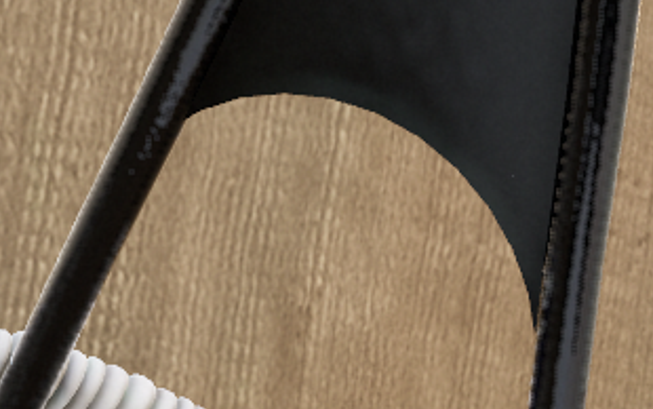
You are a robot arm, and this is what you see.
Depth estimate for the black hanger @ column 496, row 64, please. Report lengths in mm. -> 189
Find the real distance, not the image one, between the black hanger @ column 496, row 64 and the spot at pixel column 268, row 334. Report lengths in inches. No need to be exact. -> 14
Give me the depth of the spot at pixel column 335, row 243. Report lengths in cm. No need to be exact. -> 54
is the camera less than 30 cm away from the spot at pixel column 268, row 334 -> No.
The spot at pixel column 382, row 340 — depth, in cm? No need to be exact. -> 55
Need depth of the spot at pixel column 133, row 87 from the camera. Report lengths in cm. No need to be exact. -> 52
